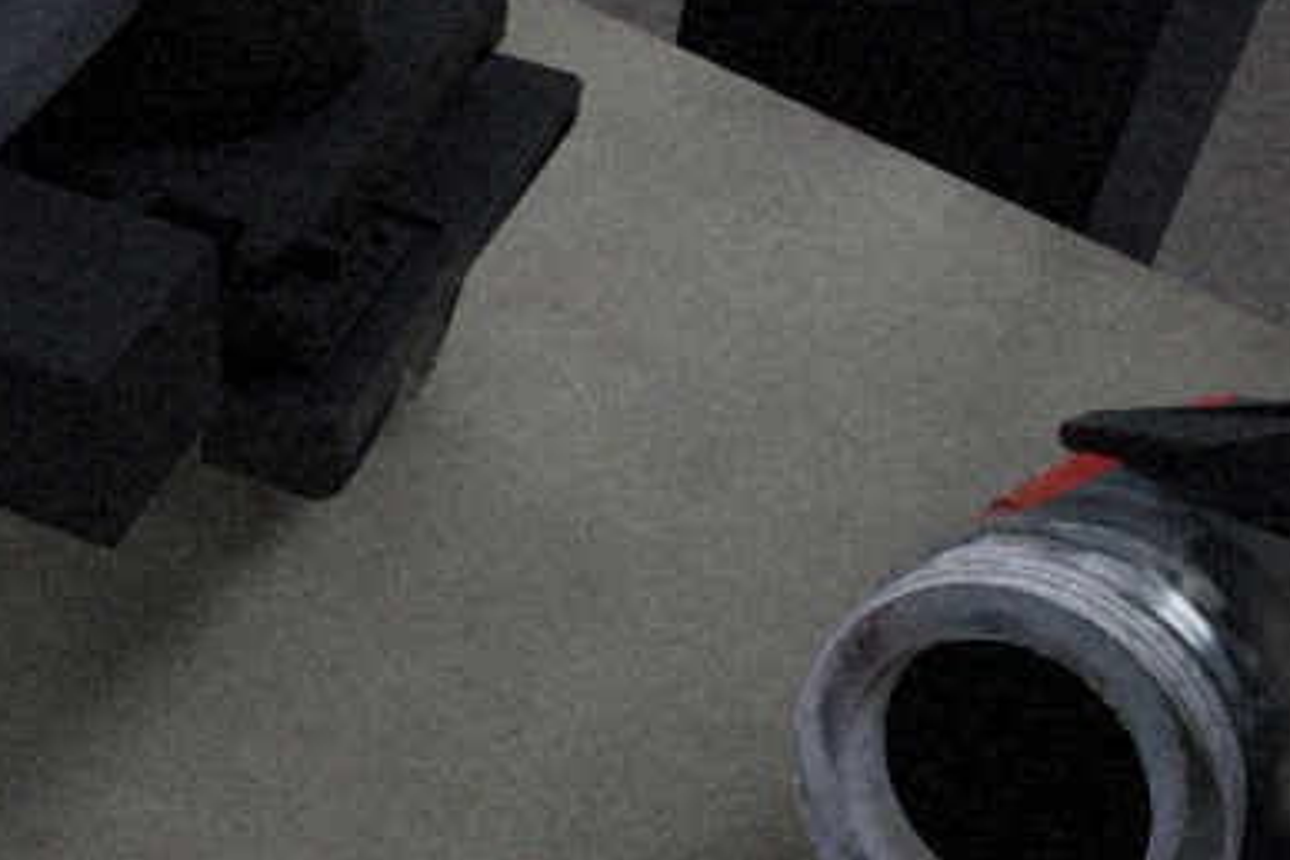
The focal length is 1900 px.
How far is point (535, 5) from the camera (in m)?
0.490
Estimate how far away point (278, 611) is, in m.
0.344
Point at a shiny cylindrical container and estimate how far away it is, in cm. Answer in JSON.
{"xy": [1085, 831], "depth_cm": 24.1}
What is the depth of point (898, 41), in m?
0.550
